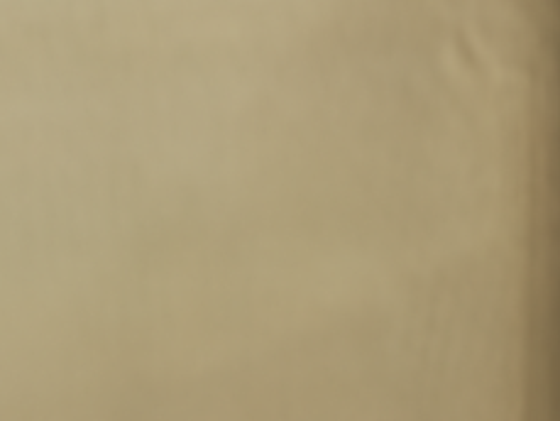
I'd like the distance from the camera to pixel <189, 130>.
1: 84 cm
2: 18 cm
3: 180 cm
4: 39 cm
2

Depth to pixel <355, 187>, please.
1: 18 cm
2: 29 cm
3: 12 cm
1

Guess how far pixel <282, 13> is from the lens.
1: 33 cm
2: 125 cm
3: 65 cm
4: 17 cm
4

Pixel <155, 143> is how far from the camera?
1: 29 cm
2: 18 cm
2

